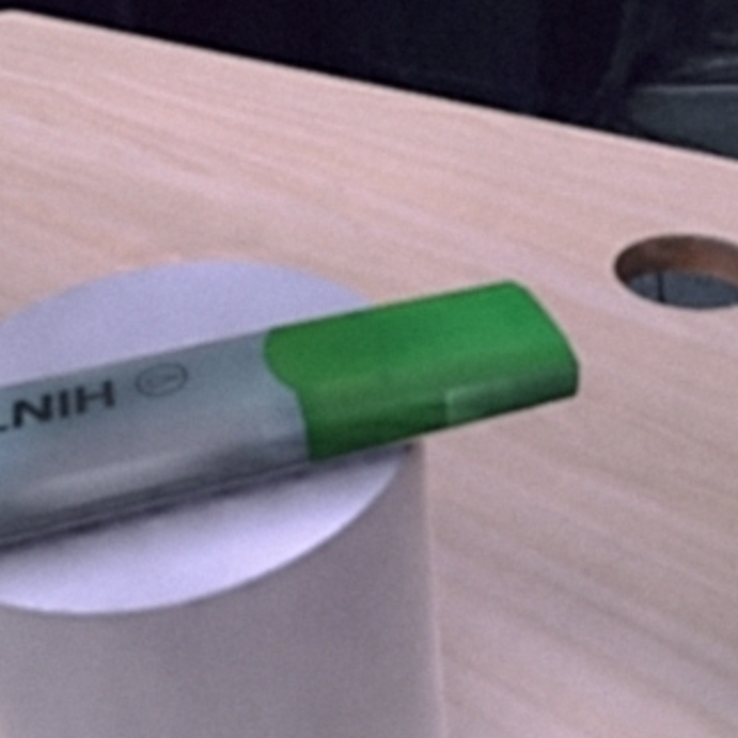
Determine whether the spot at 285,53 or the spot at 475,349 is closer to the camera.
the spot at 475,349
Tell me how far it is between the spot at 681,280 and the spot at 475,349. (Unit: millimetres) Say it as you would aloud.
one thousand three hundred eighty millimetres
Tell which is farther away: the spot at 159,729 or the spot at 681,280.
the spot at 681,280
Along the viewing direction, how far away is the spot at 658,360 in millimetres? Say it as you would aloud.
three hundred thirteen millimetres
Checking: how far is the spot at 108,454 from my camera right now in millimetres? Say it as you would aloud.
one hundred thirty millimetres
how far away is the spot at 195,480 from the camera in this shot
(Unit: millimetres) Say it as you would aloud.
one hundred thirty-four millimetres
